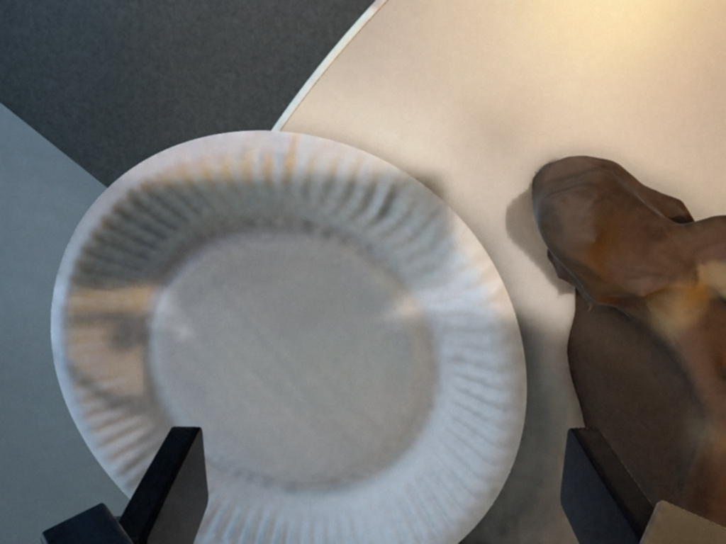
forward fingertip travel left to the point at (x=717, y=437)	5cm.
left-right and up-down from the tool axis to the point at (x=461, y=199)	Right by 4cm; up by 4cm.
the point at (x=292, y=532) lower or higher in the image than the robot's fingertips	Lower.
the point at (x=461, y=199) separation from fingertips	13cm.
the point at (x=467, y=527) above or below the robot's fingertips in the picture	Below.
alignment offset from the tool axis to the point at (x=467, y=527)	Right by 4cm; down by 11cm.
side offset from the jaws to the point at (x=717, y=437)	Right by 12cm.
